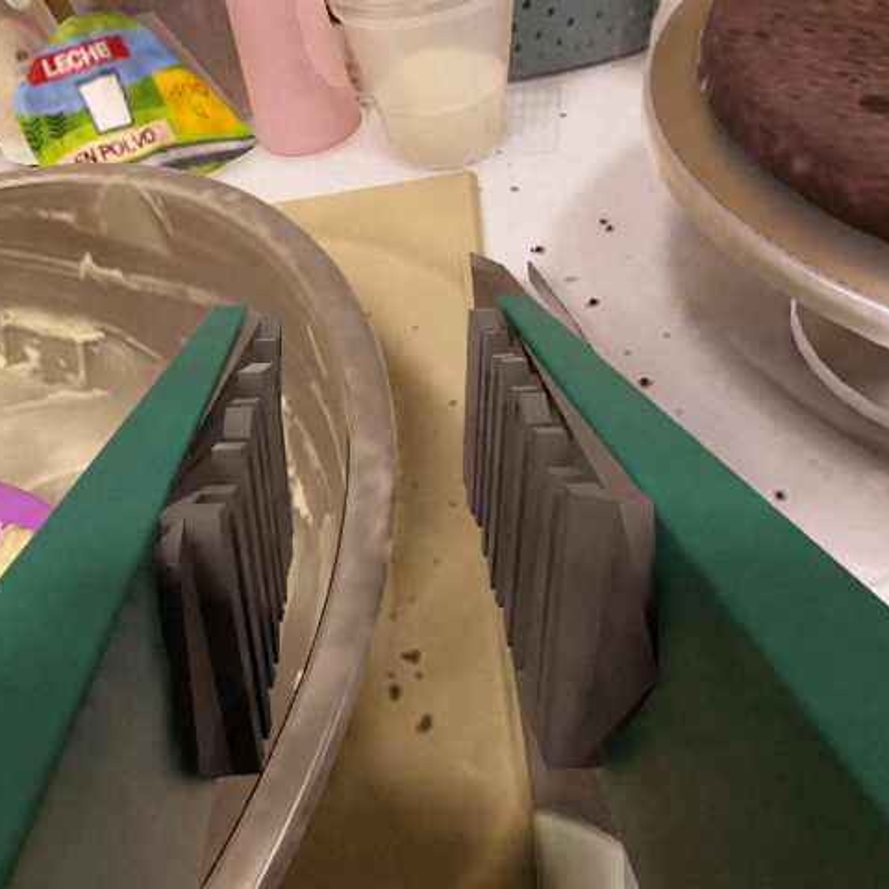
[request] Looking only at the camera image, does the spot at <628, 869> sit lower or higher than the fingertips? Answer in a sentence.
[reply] In the camera image, the spot at <628, 869> appears lower than the fingertips.
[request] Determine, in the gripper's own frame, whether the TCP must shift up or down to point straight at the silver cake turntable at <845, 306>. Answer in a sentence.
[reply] Go down.
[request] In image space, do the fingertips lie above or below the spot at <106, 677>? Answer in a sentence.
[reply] In the photo, the fingertips are above the spot at <106, 677>.
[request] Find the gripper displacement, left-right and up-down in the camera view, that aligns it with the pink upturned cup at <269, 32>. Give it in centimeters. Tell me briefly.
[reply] 4.8 centimetres left and 6.6 centimetres up.
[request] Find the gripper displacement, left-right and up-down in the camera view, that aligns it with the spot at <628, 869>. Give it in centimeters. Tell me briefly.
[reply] 8.0 centimetres right and 17.9 centimetres down.
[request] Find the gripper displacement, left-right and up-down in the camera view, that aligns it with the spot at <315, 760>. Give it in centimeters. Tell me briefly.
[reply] 1.0 centimetres left and 7.1 centimetres down.
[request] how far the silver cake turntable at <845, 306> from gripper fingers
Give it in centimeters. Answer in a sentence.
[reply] It measures 15.4 centimetres.
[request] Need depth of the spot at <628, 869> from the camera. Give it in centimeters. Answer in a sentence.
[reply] It's about 20.9 centimetres away.
